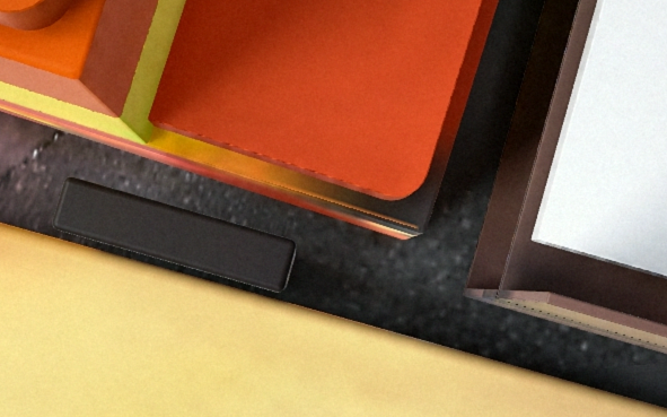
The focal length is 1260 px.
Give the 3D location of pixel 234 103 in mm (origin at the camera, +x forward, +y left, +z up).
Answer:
(385, 30, 32)

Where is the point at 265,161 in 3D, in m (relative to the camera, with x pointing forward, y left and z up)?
(0.399, 0.021, 0.015)

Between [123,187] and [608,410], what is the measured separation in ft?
0.625

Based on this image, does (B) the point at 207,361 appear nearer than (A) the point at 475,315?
Yes

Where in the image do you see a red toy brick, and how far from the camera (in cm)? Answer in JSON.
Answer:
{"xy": [264, 98], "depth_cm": 38.6}

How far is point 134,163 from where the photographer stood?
1.532ft

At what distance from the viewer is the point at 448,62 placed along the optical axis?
1.273 feet

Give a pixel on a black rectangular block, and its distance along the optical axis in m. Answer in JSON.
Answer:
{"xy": [240, 245], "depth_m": 0.341}

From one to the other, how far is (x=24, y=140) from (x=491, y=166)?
17.3 cm

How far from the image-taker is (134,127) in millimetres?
365

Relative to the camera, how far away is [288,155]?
0.385m

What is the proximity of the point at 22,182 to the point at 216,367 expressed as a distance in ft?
0.365

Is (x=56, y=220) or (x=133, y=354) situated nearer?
(x=56, y=220)

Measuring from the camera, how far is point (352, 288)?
467 millimetres

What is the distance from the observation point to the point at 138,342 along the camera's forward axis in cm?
41.2

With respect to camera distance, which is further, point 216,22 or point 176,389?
point 176,389

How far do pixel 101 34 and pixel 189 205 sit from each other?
0.191 meters

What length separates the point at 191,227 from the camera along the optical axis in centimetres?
34.1

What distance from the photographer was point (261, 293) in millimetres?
466
